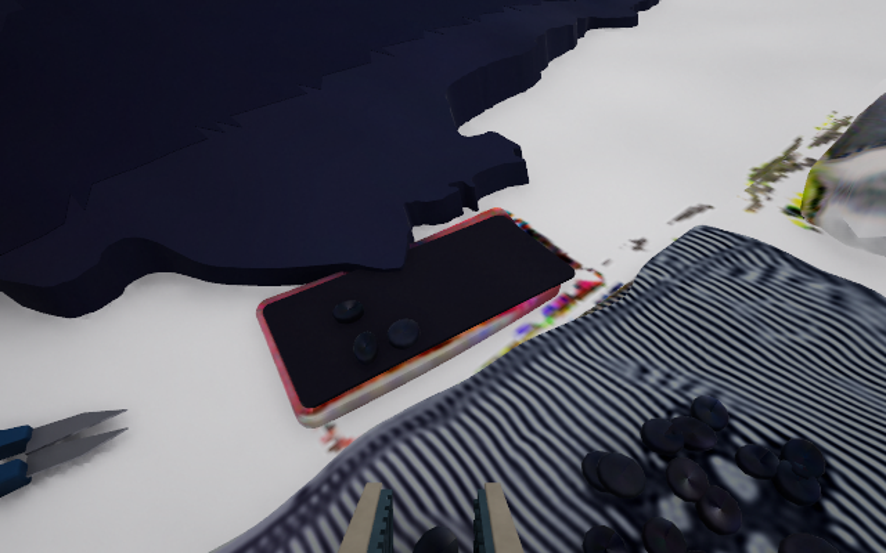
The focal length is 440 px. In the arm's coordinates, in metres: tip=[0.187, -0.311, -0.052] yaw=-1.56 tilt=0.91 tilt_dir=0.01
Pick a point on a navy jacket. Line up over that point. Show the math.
Navy jacket: at (291, 224)
Going straight down, the gripper lands at: (434, 552)
Error right in the picture ≈ -0.082 m
Error up in the picture ≈ 0.159 m
Picture right, in the arm's axes = (cos(yaw), sin(yaw)) = (cos(-1.56), sin(-1.56)) = (0.011, -1.000)
Picture up, in the arm's axes = (-sin(yaw), cos(yaw)) = (1.000, 0.011)
Move = error right × picture right + error up × picture up = -0.082 × (0.011, -1.000) + 0.159 × (1.000, 0.011) = (0.158, 0.084) m
Target = tip + move = (0.187, -0.311) + (0.158, 0.084) = (0.345, -0.227) m
Distance to move = √(0.158² + 0.084²) = 0.179 m
Already lined up (within 0.02 m)? 0.179 ≥ 0.02, so no
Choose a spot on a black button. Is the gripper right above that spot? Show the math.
Black button: at (719, 418)
Going straight down, the gripper lands at: (434, 552)
Error right in the picture ≈ 0.105 m
Error up in the picture ≈ 0.043 m
Picture right, in the arm's axes = (cos(yaw), sin(yaw)) = (cos(-1.56), sin(-1.56)) = (0.011, -1.000)
Picture up, in the arm's axes = (-sin(yaw), cos(yaw)) = (1.000, 0.011)
Move = error right × picture right + error up × picture up = 0.105 × (0.011, -1.000) + 0.043 × (1.000, 0.011) = (0.044, -0.105) m
Target = tip + move = (0.187, -0.311) + (0.044, -0.105) = (0.231, -0.416) m
Distance to move = √(0.044² + (-0.105)²) = 0.114 m
Lined up (within 0.02 m)? 0.114 ≥ 0.02, so no
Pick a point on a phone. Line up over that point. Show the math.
Phone: at (465, 278)
Going straight down, the gripper lands at: (434, 552)
Error right in the picture ≈ 0.014 m
Error up in the picture ≈ 0.125 m
Picture right, in the arm's axes = (cos(yaw), sin(yaw)) = (cos(-1.56), sin(-1.56)) = (0.011, -1.000)
Picture up, in the arm's axes = (-sin(yaw), cos(yaw)) = (1.000, 0.011)
Move = error right × picture right + error up × picture up = 0.014 × (0.011, -1.000) + 0.125 × (1.000, 0.011) = (0.125, -0.013) m
Target = tip + move = (0.187, -0.311) + (0.125, -0.013) = (0.312, -0.324) m
Distance to move = √(0.125² + (-0.013)²) = 0.126 m
Already lined up (within 0.02 m)? 0.126 ≥ 0.02, so no
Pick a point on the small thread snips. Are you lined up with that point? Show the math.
Small thread snips: at (50, 432)
Going straight down, the gripper lands at: (434, 552)
Error right in the picture ≈ -0.155 m
Error up in the picture ≈ 0.045 m
Picture right, in the arm's axes = (cos(yaw), sin(yaw)) = (cos(-1.56), sin(-1.56)) = (0.011, -1.000)
Picture up, in the arm's axes = (-sin(yaw), cos(yaw)) = (1.000, 0.011)
Move = error right × picture right + error up × picture up = -0.155 × (0.011, -1.000) + 0.045 × (1.000, 0.011) = (0.043, 0.155) m
Target = tip + move = (0.187, -0.311) + (0.043, 0.155) = (0.230, -0.156) m
Distance to move = √(0.043² + 0.155²) = 0.161 m
Lined up (within 0.02 m)? 0.161 ≥ 0.02, so no
